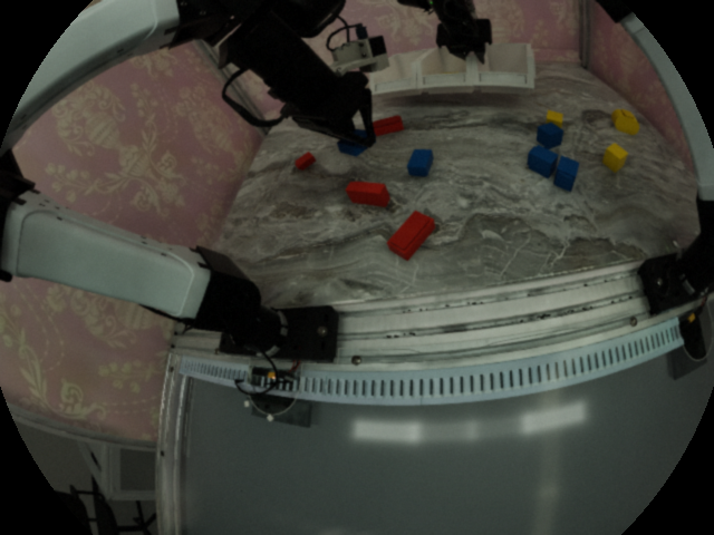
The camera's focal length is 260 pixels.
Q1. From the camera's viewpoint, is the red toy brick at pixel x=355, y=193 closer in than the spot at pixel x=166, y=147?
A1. Yep

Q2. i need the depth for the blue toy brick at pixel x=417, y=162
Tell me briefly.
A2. 38.9 centimetres or so.

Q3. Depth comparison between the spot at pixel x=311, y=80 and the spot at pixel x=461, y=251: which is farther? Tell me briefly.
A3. The spot at pixel x=461, y=251, by depth.

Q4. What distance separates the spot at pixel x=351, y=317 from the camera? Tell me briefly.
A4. Somewhere near 34.0 centimetres.

